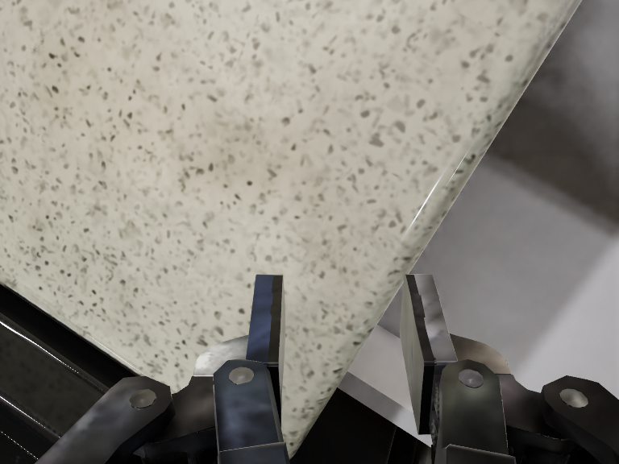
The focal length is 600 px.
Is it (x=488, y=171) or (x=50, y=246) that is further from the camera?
(x=488, y=171)

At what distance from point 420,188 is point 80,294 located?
0.18 meters

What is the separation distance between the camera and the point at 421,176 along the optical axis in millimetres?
246

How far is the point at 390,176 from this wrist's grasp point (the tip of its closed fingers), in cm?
9.6

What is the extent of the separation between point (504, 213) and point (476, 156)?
5.69 inches

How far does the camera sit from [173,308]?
29.1cm

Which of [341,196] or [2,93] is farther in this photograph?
[2,93]

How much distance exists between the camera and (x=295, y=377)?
280 millimetres

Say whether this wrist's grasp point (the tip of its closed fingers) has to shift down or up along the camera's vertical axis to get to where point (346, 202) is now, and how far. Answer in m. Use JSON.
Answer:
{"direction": "up", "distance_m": 0.031}

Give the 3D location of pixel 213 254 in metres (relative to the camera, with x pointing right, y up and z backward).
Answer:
(-0.045, -0.010, -0.279)

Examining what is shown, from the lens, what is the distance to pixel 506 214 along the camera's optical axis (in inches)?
14.81

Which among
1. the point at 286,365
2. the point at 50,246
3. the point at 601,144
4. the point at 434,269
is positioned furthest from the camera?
the point at 434,269

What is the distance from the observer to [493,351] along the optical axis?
137 millimetres

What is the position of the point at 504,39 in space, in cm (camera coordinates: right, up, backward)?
(7.4, 7.3, -22.8)

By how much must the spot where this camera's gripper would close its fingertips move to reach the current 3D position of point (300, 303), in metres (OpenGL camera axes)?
(-0.014, -0.013, -0.105)

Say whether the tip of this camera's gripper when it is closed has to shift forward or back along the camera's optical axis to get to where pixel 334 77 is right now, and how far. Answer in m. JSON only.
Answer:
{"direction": "forward", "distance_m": 0.081}

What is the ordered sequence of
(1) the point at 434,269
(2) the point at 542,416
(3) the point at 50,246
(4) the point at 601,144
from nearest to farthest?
1. (2) the point at 542,416
2. (3) the point at 50,246
3. (4) the point at 601,144
4. (1) the point at 434,269

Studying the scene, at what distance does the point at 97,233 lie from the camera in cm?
29.4

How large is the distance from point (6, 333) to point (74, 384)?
4.3 cm

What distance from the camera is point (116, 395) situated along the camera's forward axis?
0.12 m

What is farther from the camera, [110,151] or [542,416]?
[110,151]

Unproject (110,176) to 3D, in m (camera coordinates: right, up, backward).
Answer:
(-0.094, 0.026, -0.286)

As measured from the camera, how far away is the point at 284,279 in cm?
27.2

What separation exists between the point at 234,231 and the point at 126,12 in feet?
0.35

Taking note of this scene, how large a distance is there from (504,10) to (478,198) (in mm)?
168

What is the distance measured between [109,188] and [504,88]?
18.2cm

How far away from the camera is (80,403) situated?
10.88 inches
